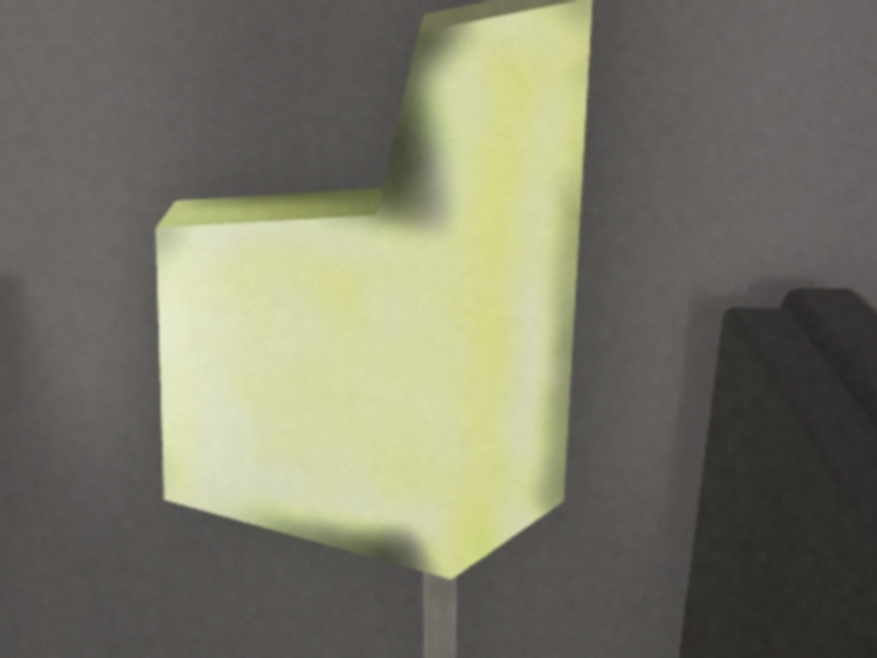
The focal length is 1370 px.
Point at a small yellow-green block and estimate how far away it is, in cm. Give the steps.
Position in the image: (457, 397)
Endpoints: (159, 308), (573, 332)
Span in the image = sqrt((573 - 159)^2 + (332 - 308)^2) = 415 px
True span ≈ 2.3 cm
Distance = focal length * true span / span in the image = 1370 * 2.3 / 415 = 7.6 cm
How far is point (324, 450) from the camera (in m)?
0.081
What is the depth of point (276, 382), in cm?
7.9
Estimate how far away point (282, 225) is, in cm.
7.6
